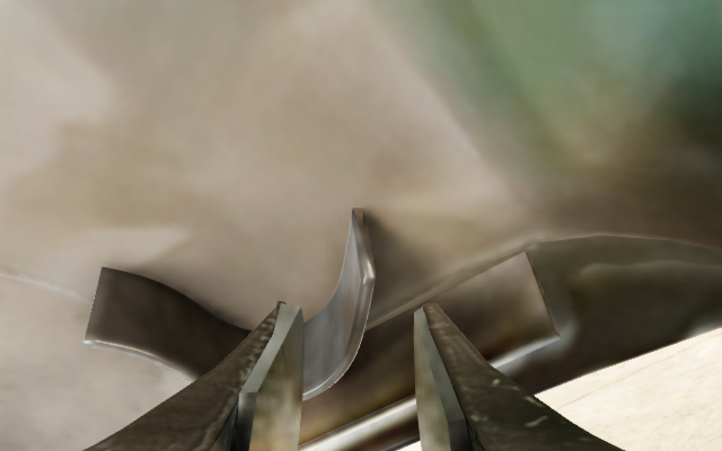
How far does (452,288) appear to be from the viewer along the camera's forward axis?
6.46 inches

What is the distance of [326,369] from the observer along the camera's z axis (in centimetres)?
15.9

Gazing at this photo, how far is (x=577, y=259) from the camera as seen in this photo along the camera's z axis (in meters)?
0.152

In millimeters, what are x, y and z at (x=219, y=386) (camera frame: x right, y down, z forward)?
(-20, 23, 97)

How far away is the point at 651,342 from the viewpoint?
13.0 centimetres

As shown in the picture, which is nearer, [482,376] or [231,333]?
[482,376]

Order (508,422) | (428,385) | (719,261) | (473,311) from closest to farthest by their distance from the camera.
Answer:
(508,422) → (428,385) → (719,261) → (473,311)

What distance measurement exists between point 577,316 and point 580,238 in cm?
2.0

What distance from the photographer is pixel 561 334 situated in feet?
0.470

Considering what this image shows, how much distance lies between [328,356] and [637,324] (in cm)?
6.9

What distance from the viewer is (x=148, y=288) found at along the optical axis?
0.513ft

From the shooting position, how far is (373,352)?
167 mm

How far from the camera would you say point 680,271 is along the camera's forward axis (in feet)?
0.441

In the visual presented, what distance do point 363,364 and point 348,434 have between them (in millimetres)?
17

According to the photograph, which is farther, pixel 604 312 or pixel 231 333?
pixel 231 333

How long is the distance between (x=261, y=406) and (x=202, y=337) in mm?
71

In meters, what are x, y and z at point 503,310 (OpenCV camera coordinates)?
(0.032, 0.019, 0.151)

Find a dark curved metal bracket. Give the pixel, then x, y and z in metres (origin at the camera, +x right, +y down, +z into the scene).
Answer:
(201, 334), at (-0.038, 0.026, 0.160)
